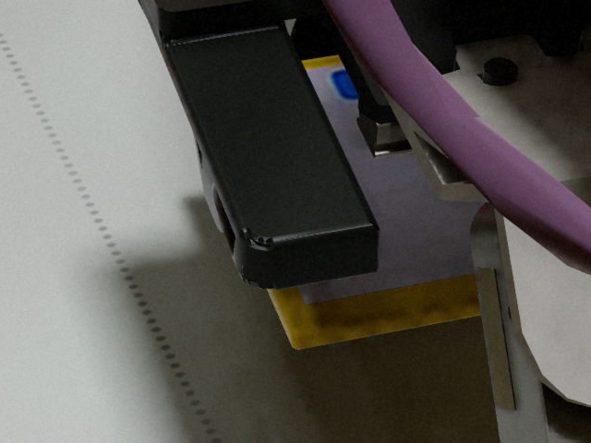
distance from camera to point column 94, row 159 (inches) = 23
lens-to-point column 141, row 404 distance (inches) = 21
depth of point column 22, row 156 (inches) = 23
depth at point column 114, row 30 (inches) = 24
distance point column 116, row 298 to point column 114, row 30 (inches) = 4
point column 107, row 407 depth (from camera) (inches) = 21
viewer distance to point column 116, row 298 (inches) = 22
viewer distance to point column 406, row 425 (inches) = 21
